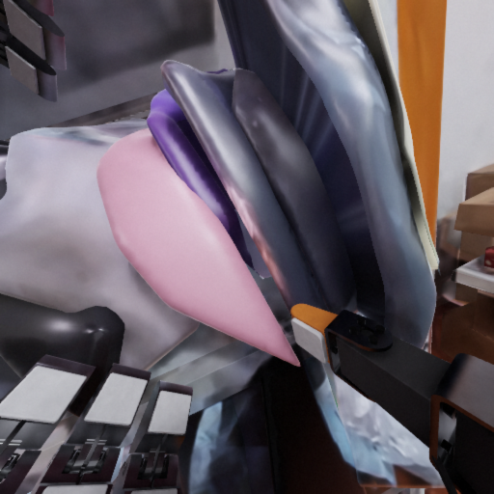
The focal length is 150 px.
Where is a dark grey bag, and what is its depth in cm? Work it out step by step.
Position in the image: (319, 227)
Opposite edges: (239, 67), (358, 311)
Apparent size = √((358 − 239)² + (311 − 67)²) = 271 px
Actual size ≈ 25.7 cm
Distance = focal length × actual size / apparent size = 150 × 25.7 / 271 = 14.2 cm
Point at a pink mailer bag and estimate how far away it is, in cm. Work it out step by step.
Position in the image: (165, 240)
Opposite edges: (105, 152), (257, 348)
Apparent size = √((257 − 105)² + (348 − 152)²) = 248 px
Actual size ≈ 20.0 cm
Distance = focal length × actual size / apparent size = 150 × 20.0 / 248 = 12.1 cm
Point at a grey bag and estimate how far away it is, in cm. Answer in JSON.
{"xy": [215, 96], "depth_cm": 12.5}
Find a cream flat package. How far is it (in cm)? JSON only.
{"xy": [370, 15], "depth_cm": 8.0}
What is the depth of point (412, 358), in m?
0.067
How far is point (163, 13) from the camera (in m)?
0.295
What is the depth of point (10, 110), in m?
0.362
